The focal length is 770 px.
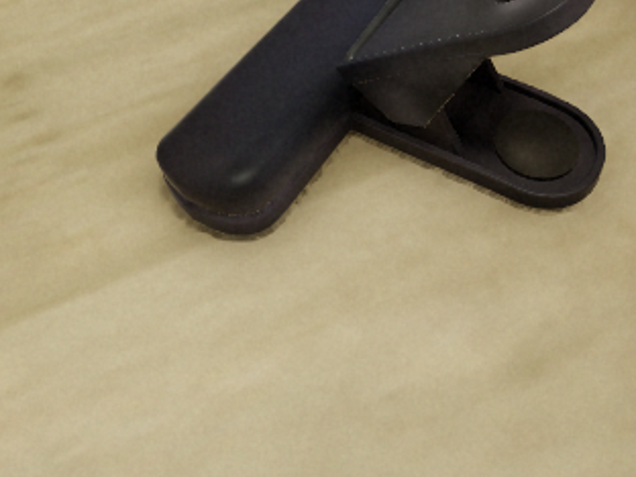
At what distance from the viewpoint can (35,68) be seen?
0.152m

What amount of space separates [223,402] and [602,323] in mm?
55

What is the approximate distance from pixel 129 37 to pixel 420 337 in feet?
0.293

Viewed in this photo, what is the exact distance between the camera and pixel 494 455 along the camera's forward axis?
104 mm

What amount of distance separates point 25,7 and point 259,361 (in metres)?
0.104

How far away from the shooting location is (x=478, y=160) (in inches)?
5.13

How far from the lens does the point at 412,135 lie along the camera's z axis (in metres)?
0.133

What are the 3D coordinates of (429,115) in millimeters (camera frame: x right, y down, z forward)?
(18, -20, 124)

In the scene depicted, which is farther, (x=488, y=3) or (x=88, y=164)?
(x=88, y=164)

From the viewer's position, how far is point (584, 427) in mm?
106

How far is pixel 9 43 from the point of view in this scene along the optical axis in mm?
158

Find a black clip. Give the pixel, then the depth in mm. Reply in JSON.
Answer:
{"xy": [425, 21], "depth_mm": 121}

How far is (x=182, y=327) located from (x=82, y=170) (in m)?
0.039

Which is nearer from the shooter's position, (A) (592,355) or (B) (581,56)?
(A) (592,355)

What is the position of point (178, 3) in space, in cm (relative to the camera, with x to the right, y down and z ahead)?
(-3.1, -5.2, 16.4)

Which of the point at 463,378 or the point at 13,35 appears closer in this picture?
the point at 463,378

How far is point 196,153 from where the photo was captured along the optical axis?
0.120 metres

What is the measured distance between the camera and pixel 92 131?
0.141 meters
